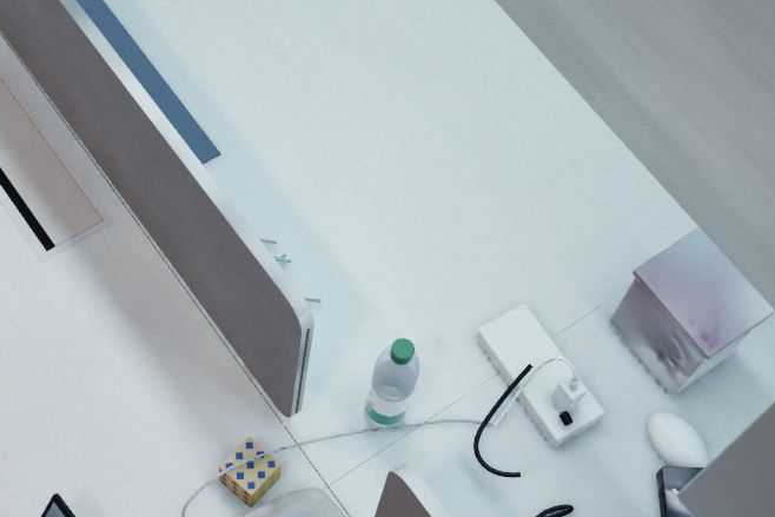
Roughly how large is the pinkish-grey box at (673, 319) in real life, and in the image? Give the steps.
True span: about 19.0 cm
Opposite edges: (636, 353), (734, 265)
Span in the image = sqrt((734 - 636)^2 + (353 - 265)^2) = 132 px
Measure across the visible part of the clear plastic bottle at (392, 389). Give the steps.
True span: about 5.7 cm
Opposite edges: (370, 383), (412, 395)
Span in the image = sqrt((412 - 370)^2 + (395 - 383)^2) = 44 px
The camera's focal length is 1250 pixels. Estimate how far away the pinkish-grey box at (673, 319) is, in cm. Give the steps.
Distance = focal length * true span / span in the image = 1250 * 19.0 / 132 = 179.9 cm
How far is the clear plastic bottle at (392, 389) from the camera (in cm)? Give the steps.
Distance = focal length * true span / span in the image = 1250 * 5.7 / 44 = 161.9 cm
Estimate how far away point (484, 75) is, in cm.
200.5
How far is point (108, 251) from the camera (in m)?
1.807
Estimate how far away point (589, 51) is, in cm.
298.9
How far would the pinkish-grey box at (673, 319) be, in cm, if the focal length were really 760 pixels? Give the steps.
Distance = focal length * true span / span in the image = 760 * 19.0 / 132 = 109.4 cm
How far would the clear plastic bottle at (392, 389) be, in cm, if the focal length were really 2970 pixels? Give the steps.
Distance = focal length * true span / span in the image = 2970 * 5.7 / 44 = 384.8 cm
